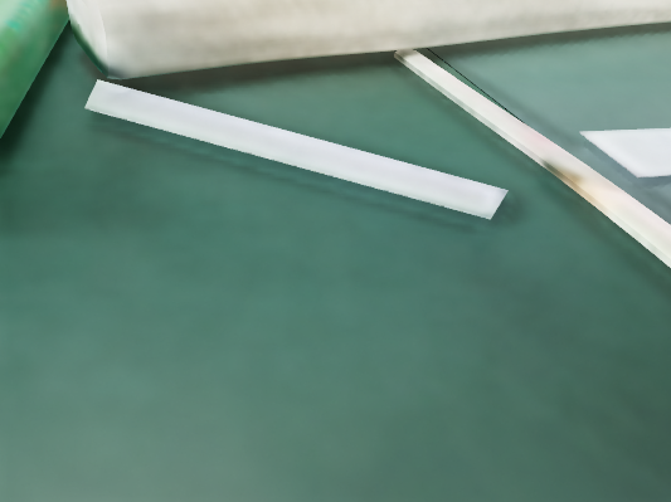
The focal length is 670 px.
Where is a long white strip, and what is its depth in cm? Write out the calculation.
Pixel: (200, 125)
Endpoints: (90, 93), (499, 205)
Apparent size = √((499 − 90)² + (205 − 93)²) = 424 px
Physical size ≈ 9.6 cm
Depth = focal length × physical size ÷ apparent size = 670 × 9.6 ÷ 424 = 15.2 cm
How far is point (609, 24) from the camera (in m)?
0.263
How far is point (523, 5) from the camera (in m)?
0.226
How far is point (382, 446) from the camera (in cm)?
8.9
